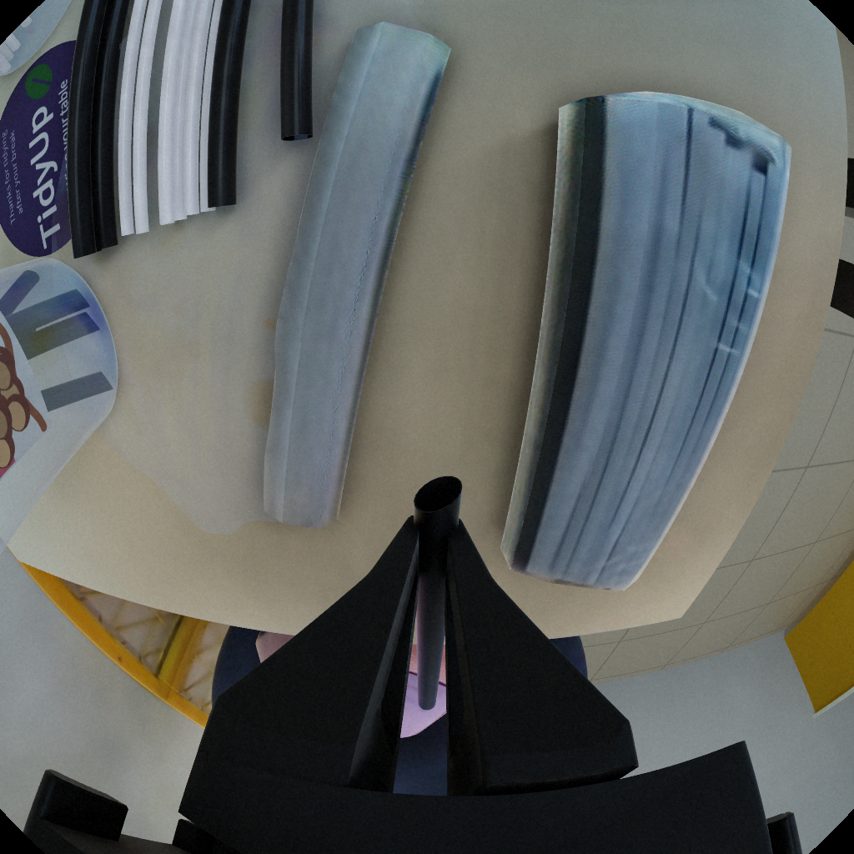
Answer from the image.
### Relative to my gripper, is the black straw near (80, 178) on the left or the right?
Left, that's it.

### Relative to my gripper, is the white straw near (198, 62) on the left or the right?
Left, that's it.

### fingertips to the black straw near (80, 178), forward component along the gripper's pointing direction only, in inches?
1.7 in along the approach axis.

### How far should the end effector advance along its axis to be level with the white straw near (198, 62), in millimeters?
Looks like 58 mm.

